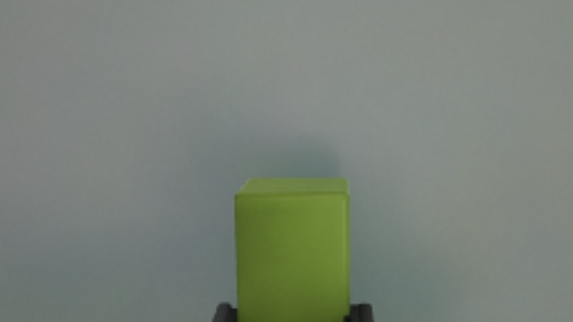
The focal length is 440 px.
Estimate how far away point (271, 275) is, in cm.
10.9
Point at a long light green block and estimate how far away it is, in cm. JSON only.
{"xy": [278, 309], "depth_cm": 11.0}
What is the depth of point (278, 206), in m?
0.107
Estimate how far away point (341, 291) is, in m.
0.110
